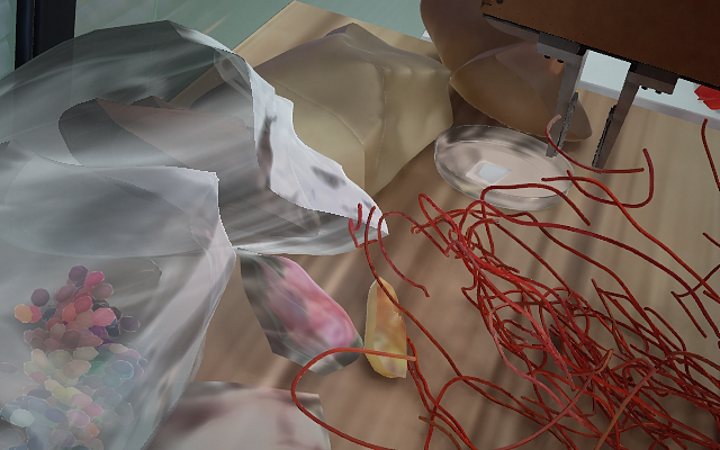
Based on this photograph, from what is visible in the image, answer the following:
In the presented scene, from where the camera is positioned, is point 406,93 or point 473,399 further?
point 406,93

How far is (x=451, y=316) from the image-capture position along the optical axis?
1.873 feet

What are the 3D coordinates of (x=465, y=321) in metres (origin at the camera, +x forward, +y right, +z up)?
(0.570, 0.054, -0.049)

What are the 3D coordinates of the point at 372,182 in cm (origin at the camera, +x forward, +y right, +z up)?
(64.9, 0.8, 2.5)

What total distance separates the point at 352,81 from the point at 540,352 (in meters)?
0.198

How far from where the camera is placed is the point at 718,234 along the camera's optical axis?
2.299 feet

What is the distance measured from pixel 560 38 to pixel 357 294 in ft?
0.638

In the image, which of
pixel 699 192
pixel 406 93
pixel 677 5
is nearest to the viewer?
pixel 677 5

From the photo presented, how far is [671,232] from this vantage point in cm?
69.1

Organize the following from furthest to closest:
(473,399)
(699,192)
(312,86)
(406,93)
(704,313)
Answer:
1. (699,192)
2. (406,93)
3. (312,86)
4. (473,399)
5. (704,313)

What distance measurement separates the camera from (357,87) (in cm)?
64.8

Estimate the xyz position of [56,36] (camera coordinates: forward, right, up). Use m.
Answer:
(0.602, -0.164, 0.102)

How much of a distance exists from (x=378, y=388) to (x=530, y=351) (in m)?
0.091

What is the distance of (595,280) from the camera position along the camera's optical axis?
627mm

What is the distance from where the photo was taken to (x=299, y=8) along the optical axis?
88.5 cm

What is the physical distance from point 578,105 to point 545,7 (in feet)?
0.478

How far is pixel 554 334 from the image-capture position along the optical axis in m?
0.569

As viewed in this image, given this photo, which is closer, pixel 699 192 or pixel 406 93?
pixel 406 93

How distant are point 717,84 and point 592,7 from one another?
0.081 m

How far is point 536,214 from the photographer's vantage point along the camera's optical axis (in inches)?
26.68

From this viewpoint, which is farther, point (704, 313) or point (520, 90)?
point (520, 90)

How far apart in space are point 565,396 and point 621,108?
0.691ft

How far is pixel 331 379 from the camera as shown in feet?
1.676
